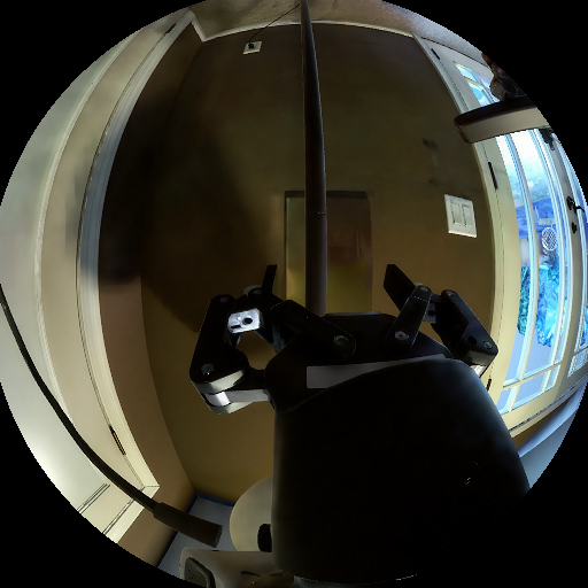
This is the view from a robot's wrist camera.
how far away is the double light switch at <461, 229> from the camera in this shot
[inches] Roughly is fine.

17

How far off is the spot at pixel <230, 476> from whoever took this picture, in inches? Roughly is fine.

23

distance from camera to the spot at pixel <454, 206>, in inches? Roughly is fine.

17

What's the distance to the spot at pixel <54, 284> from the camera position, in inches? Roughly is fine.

9

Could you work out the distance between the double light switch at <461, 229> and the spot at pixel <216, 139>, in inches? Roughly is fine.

30

